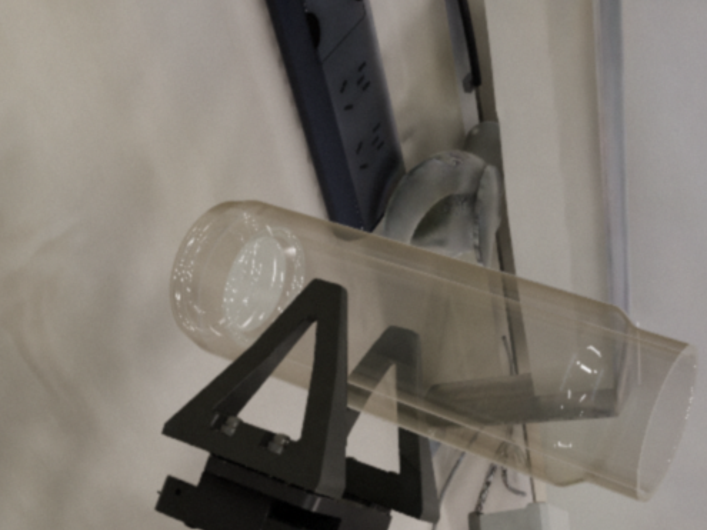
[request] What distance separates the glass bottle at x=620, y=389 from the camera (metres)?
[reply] 0.374 m
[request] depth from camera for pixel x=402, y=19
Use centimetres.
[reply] 64.8 cm
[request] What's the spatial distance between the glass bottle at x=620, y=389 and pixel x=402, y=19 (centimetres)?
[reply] 33.4 cm
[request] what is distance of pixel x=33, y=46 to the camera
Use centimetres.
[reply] 42.8 cm
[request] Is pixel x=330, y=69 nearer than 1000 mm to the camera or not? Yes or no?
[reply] yes
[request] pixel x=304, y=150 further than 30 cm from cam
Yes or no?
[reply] yes
